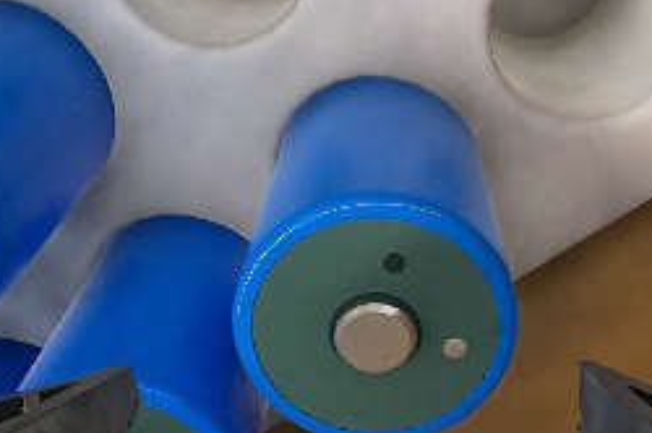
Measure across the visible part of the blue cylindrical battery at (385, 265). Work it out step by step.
Actual size ≈ 3.8 cm
Opposite edges: (256, 224), (518, 308)
Size in the image = sqrt((518 - 256)^2 + (308 - 224)^2) = 275 px
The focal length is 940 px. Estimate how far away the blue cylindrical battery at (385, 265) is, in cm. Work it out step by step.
Depth = focal length * actual size / size in the image = 940 * 3.8 / 275 = 13.0 cm
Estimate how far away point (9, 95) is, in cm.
14.2
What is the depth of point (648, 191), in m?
0.183
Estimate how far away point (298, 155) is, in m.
0.150
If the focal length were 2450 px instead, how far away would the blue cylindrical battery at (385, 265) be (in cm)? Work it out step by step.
Depth = focal length * actual size / size in the image = 2450 * 3.8 / 275 = 33.9 cm
